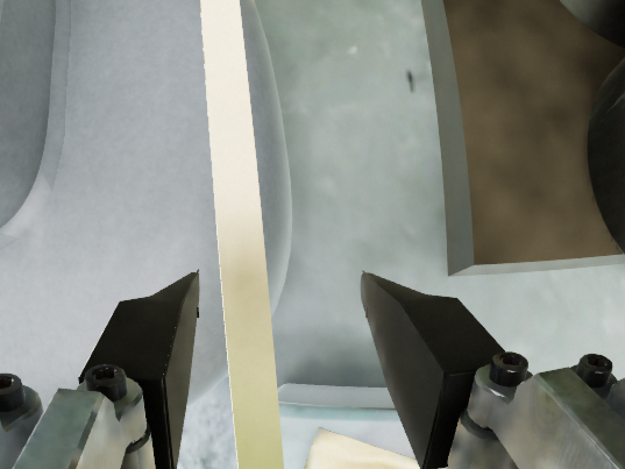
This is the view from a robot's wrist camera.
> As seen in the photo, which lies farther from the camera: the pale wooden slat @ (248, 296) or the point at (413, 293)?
The pale wooden slat @ (248, 296)
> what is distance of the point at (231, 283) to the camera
Roughly 15.3 cm
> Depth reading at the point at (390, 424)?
Roughly 35.7 cm
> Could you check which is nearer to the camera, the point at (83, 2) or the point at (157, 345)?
The point at (157, 345)
